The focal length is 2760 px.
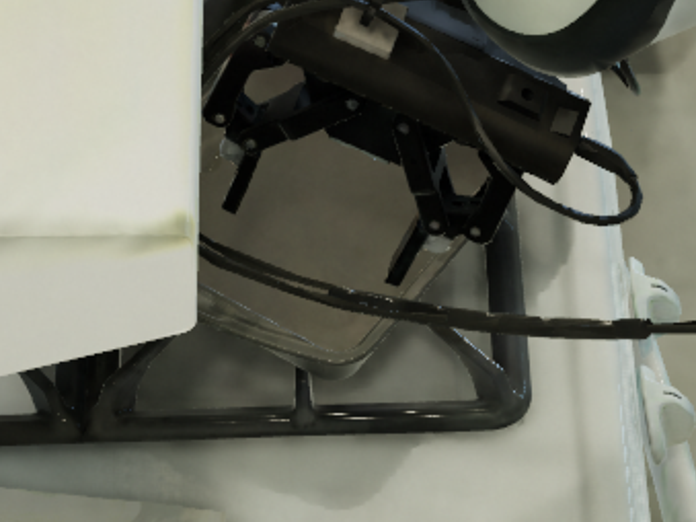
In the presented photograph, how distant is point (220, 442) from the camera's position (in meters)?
1.429

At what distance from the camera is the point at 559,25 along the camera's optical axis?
102.7 cm

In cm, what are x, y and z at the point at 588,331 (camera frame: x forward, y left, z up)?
(102.1, -8.9, -2.6)

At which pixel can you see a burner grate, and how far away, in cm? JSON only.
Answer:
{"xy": [512, 352], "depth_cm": 145.0}

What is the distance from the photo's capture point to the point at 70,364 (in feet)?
4.760

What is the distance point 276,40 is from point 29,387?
0.364 meters

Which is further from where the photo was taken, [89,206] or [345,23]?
[345,23]

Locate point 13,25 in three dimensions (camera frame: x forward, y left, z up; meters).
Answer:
(0.693, 0.084, 0.059)

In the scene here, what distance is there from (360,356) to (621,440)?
0.151m

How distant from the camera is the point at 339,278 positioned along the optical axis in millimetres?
1456

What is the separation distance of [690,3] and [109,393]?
0.479 metres

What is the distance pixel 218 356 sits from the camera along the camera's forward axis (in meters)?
1.500

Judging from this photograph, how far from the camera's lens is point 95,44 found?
2.295ft

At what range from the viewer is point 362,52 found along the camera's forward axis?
3.718ft

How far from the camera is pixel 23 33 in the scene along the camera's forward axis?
693 mm

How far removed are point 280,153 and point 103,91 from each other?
2.696 ft
